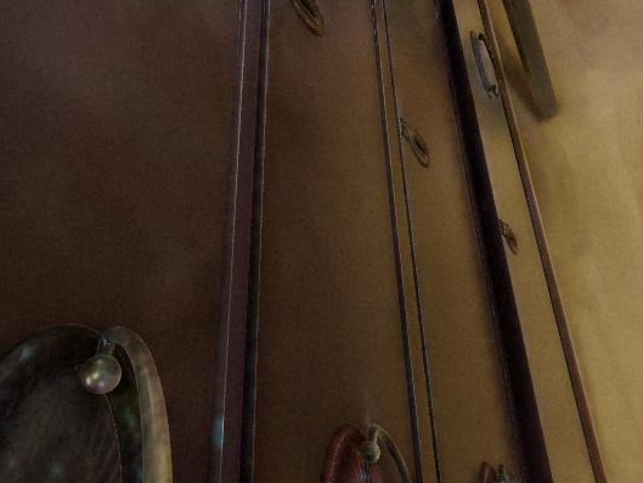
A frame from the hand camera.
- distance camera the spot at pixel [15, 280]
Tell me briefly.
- Around 10.3 cm.
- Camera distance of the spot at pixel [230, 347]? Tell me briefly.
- 16.4 cm.
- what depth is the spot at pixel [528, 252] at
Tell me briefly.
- 57.8 cm.
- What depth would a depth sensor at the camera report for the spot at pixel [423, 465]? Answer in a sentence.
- It's roughly 25.9 cm from the lens.
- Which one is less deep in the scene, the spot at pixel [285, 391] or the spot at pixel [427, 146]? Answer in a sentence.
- It's the spot at pixel [285, 391].
